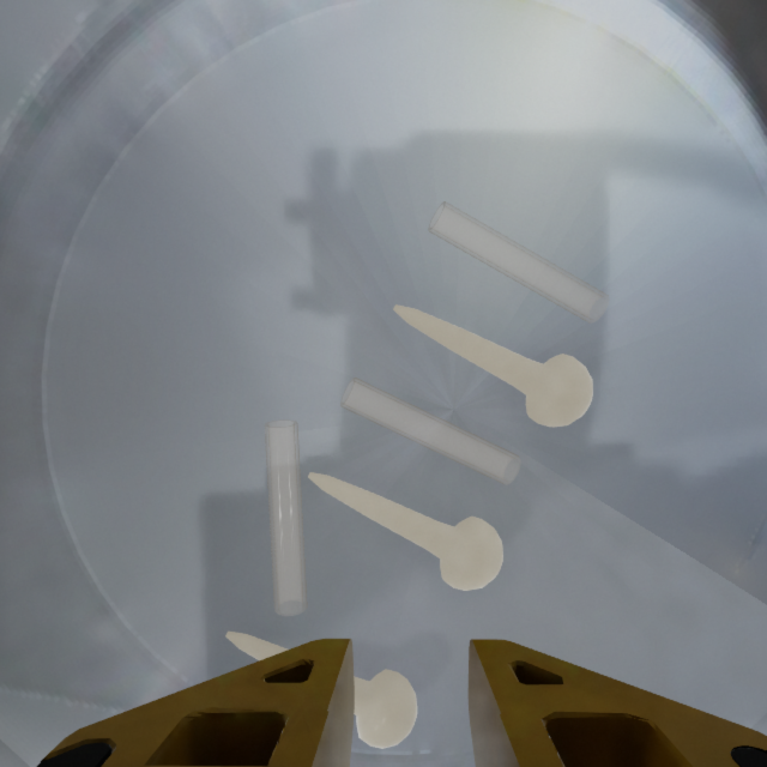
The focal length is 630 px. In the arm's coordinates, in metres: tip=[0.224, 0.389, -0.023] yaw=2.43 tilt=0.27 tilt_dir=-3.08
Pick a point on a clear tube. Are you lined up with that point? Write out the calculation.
Clear tube: pixel (279, 497)
Spot straight below the gripper: (357, 522)
Offset right in the image ≈ -0.016 m
Offset up in the image ≈ 0.010 m
Image right, in the arm's axes = (cos(yaw), sin(yaw)) = (cos(2.43), sin(2.43)) = (-0.757, 0.653)
Image up, in the arm's axes = (-sin(yaw), cos(yaw)) = (-0.653, -0.757)
Move = offset right * image right + offset up * image up = -0.016 * (-0.757, 0.653) + 0.010 * (-0.653, -0.757) = (0.006, -0.018) m
New position = tip + move = (0.224, 0.389) + (0.006, -0.018) = (0.230, 0.371) m
Distance to move = sqrt(0.006^2 + (-0.018)^2) = 0.019 m
Lined up (within 0.02 m)? 0.019 < 0.02, so yes
